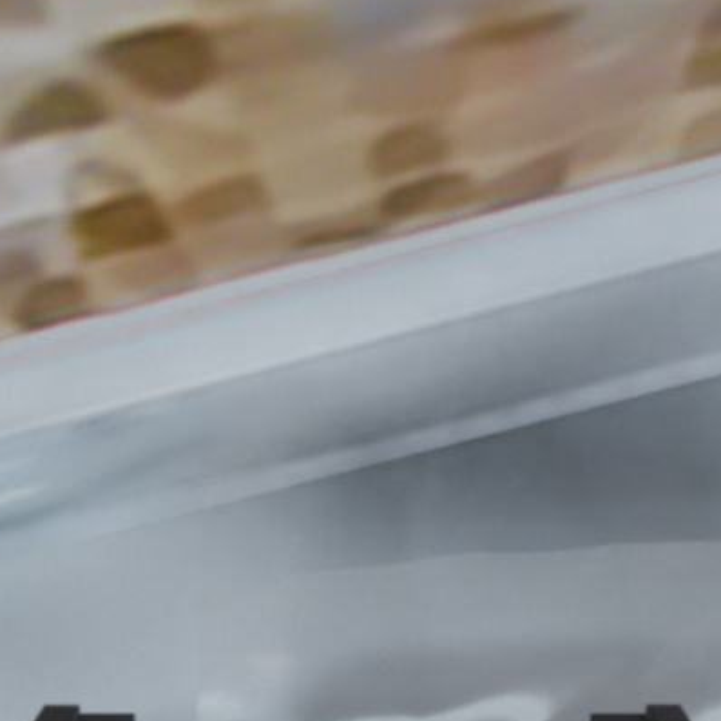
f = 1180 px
| measured depth of point [303, 326] | 10 inches. |
| measured depth of point [368, 336] | 10 inches. |
| measured depth of point [91, 605] | 12 inches. |
| measured depth of point [490, 35] | 8 inches. |
| measured depth of point [676, 35] | 8 inches. |
| measured depth of point [622, 230] | 10 inches. |
| depth of point [232, 390] | 10 inches. |
| point [91, 605] ↔ point [490, 35] distance | 7 inches. |
